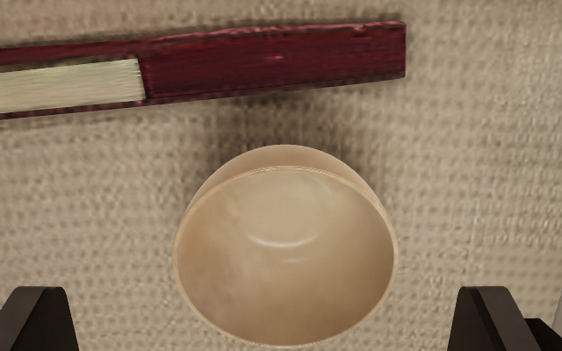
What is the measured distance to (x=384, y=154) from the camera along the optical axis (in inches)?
13.22

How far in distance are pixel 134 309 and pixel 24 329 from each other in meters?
0.316

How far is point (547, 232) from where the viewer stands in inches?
14.31

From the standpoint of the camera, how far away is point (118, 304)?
1.271ft

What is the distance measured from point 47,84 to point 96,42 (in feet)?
0.109

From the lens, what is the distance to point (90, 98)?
296mm

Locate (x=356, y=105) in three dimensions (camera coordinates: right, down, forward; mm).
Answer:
(42, -39, 321)

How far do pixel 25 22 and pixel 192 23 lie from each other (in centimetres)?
8.6

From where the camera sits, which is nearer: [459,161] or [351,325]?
[351,325]

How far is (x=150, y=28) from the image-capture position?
29.9 cm

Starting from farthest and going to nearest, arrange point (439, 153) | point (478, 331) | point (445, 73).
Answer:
point (439, 153) > point (445, 73) > point (478, 331)

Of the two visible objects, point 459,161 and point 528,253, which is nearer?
point 459,161

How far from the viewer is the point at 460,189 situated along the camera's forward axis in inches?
13.70

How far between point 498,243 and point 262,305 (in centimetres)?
15.6

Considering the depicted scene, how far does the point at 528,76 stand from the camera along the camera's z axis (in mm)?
314

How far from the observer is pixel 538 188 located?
34.8cm

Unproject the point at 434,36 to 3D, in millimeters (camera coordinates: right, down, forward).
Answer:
(81, -73, 303)
